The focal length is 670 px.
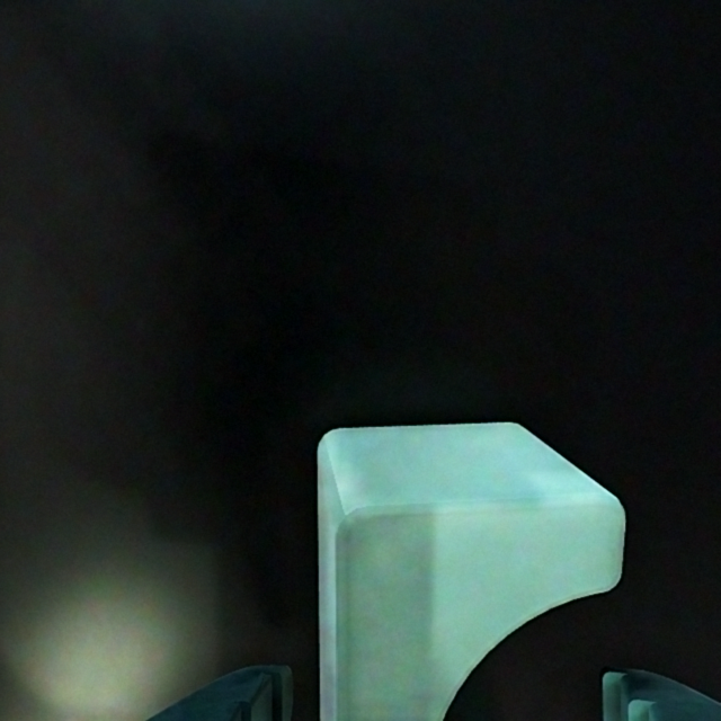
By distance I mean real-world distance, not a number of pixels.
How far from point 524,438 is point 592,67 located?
4.8 cm

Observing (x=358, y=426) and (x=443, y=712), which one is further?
(x=358, y=426)

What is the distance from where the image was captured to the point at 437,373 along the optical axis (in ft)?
0.295

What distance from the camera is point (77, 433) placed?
0.280 feet

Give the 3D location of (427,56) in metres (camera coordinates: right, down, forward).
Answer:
(0.008, -0.037, 0.082)

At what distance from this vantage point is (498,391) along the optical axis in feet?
0.300

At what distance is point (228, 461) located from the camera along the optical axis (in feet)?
0.290

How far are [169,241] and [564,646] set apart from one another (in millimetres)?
81

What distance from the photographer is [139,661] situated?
0.301ft

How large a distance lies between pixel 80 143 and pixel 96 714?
0.249 ft

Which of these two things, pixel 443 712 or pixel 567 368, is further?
pixel 567 368

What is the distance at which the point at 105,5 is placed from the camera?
77mm

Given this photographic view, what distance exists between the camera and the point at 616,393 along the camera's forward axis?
9.4 centimetres

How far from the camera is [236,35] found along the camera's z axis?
0.079 metres

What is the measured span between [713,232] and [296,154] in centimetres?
5.7

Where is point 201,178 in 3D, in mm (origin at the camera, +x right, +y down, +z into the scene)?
(-19, -22, 82)

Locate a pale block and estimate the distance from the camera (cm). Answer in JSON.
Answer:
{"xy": [420, 568], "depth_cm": 6.3}
